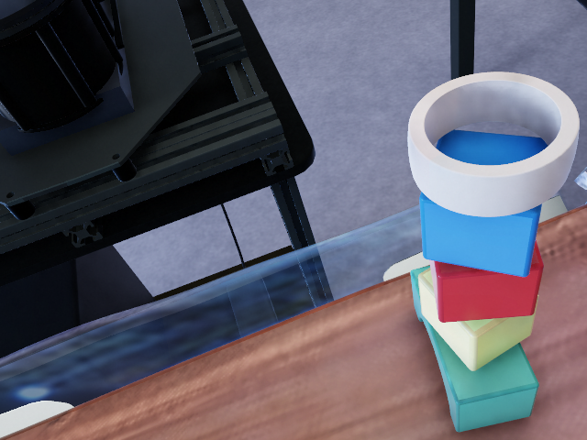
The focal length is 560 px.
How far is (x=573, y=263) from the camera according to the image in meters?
0.258

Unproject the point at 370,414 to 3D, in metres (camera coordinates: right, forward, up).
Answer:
(0.032, 0.235, -0.082)

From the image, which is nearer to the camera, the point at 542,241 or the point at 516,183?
the point at 516,183

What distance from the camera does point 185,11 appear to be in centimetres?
56.5

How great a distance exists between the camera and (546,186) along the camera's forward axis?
13.4 cm

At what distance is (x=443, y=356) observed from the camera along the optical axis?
0.211 meters

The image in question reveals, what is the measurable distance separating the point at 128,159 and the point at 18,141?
79mm

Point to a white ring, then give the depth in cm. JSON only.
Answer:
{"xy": [534, 176], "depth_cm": 13.0}

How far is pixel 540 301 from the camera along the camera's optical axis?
25.0cm

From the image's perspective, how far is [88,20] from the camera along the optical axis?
343 mm

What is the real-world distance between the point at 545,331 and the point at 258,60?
33.2 cm

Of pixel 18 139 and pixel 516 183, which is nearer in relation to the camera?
pixel 516 183

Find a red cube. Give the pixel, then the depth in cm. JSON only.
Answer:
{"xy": [459, 291], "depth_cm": 17.3}

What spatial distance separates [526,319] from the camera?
0.642 feet

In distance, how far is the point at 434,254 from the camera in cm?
16.7

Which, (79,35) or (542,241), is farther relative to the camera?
(79,35)

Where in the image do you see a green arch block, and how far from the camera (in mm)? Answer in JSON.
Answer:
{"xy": [493, 382], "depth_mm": 201}

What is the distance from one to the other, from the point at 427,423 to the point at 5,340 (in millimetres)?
511

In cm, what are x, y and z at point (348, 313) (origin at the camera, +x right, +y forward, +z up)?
(2.6, 26.8, -4.5)

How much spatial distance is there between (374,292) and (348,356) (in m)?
0.035
